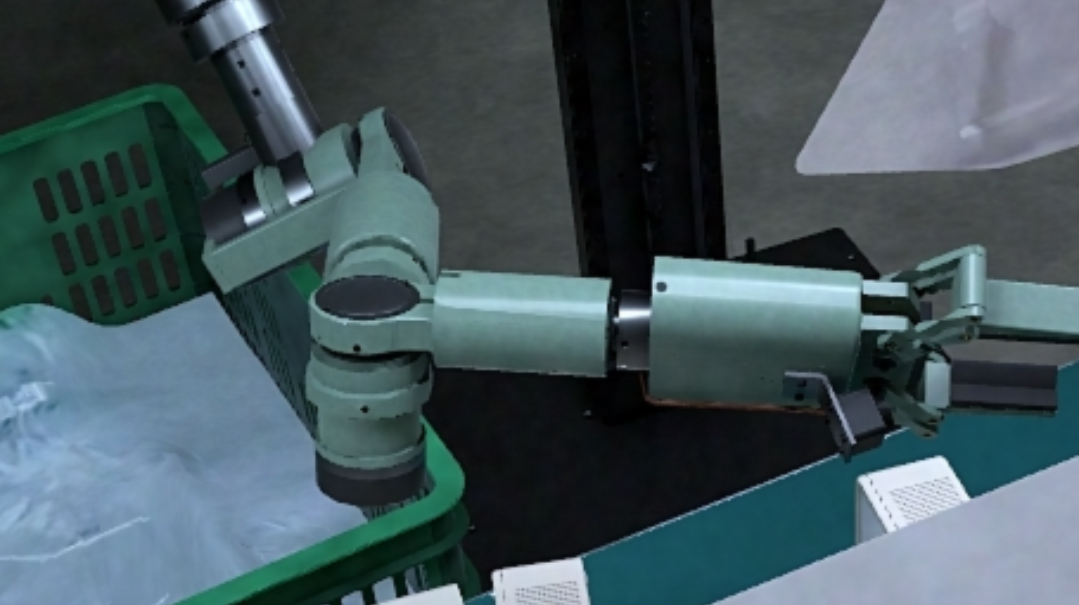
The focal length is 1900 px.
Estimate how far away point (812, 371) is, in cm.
87.3
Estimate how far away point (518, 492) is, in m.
1.848
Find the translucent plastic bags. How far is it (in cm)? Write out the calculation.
Location: (96, 376)
Edge pixels: (8, 398), (234, 326)
Apparent size = √((234 − 8)² + (398 − 326)²) = 237 px
Actual size ≈ 22.1 cm
Depth = focal length × actual size ÷ apparent size = 1900 × 22.1 ÷ 237 = 177.2 cm
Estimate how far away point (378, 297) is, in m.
0.910
